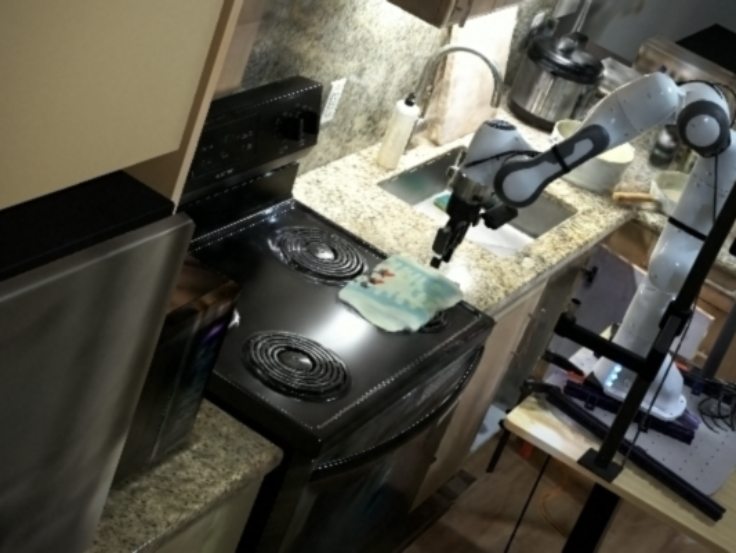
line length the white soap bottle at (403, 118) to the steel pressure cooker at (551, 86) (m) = 0.8
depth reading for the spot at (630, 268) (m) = 4.4
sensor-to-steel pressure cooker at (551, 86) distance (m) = 4.6
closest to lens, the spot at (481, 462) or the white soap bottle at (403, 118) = white soap bottle at (403, 118)
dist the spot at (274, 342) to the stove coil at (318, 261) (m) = 0.4
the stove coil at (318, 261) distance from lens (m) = 3.4
